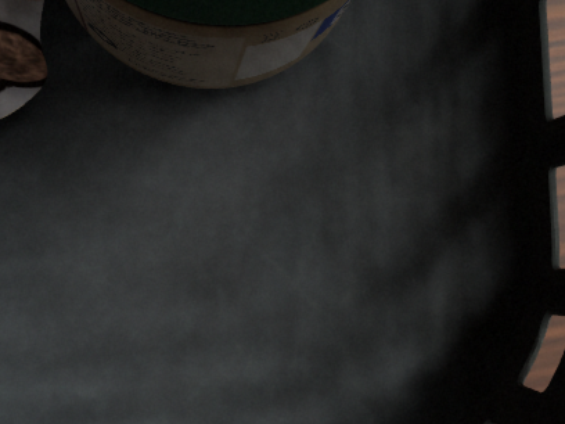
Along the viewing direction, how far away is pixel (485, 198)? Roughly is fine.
about 23 cm
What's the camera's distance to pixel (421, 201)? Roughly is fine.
about 23 cm
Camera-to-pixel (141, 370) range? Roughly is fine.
about 22 cm
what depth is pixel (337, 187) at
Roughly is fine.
about 23 cm
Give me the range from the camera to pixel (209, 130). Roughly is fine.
about 23 cm
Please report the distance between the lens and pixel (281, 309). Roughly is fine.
about 22 cm
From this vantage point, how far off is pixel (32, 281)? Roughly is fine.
about 22 cm
